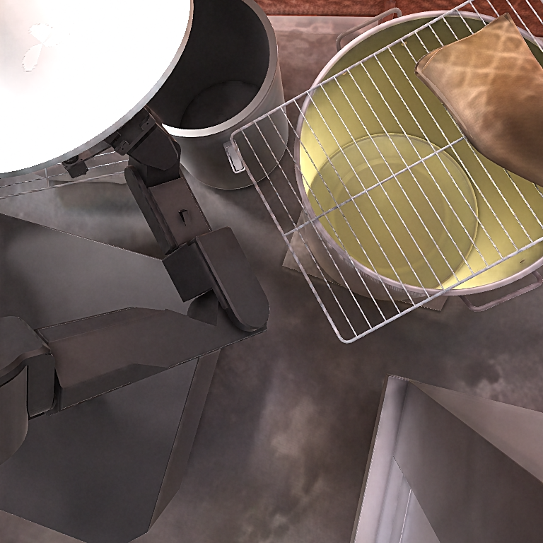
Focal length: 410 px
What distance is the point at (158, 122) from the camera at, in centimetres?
57.3
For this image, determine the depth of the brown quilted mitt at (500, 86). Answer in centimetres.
60.4
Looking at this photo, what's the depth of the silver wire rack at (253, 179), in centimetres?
66.7
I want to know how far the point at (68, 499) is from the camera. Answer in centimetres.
86.2
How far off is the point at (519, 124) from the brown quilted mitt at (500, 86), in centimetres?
6.5
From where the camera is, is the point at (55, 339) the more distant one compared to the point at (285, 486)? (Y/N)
N.
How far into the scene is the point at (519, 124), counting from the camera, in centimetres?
58.8
